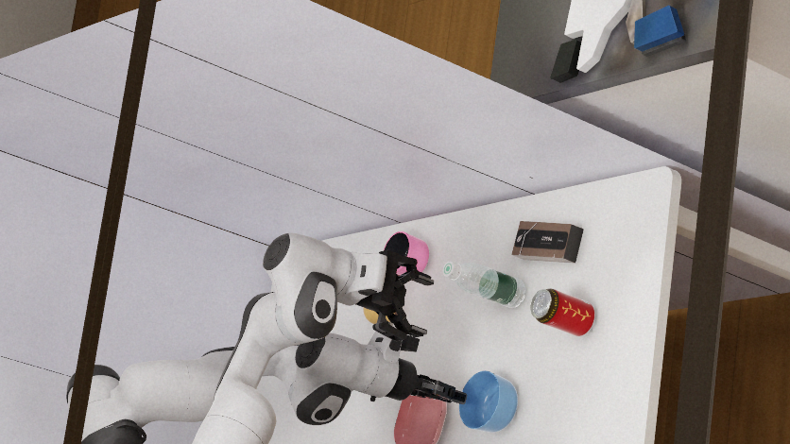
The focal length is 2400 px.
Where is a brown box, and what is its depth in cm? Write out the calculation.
Pixel: (540, 240)
Edges: (546, 261), (548, 222)
Span in the image = √((548 - 546)² + (261 - 222)²) = 39 px
Real span ≈ 7.3 cm
Distance from the camera = focal length × real span / span in the image = 2400 × 7.3 / 39 = 449.2 cm
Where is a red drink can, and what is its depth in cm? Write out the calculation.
Pixel: (551, 307)
Edges: (532, 300), (593, 323)
Span in the image = √((593 - 532)² + (323 - 300)²) = 65 px
Real span ≈ 12.0 cm
Distance from the camera = focal length × real span / span in the image = 2400 × 12.0 / 65 = 443.1 cm
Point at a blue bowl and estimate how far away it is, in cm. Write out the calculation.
Pixel: (485, 401)
Edges: (483, 430), (494, 374)
Span in the image = √((494 - 483)² + (430 - 374)²) = 57 px
Real span ≈ 10.7 cm
Distance from the camera = focal length × real span / span in the image = 2400 × 10.7 / 57 = 450.5 cm
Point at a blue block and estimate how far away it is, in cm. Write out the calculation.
Pixel: (669, 31)
Edges: (650, 14), (663, 49)
Span in the image = √((663 - 650)² + (49 - 14)²) = 37 px
Real span ≈ 6.5 cm
Distance from the camera = focal length × real span / span in the image = 2400 × 6.5 / 37 = 421.6 cm
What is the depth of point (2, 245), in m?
4.749
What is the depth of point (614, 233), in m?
4.407
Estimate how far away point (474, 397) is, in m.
4.530
